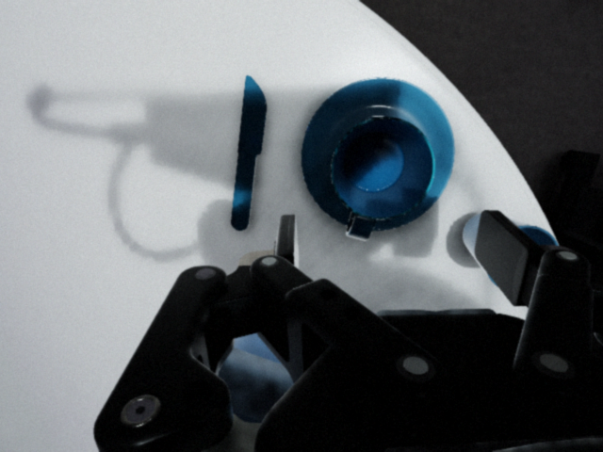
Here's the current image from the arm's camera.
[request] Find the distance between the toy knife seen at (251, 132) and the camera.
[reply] About 25.9 centimeters.
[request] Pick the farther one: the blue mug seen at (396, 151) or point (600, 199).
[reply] Point (600, 199).
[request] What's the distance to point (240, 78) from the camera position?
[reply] About 25.3 centimeters.
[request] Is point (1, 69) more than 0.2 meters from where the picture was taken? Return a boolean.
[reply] True
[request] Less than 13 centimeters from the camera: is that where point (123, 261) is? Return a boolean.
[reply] False
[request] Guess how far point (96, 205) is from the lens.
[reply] About 28.1 centimeters.
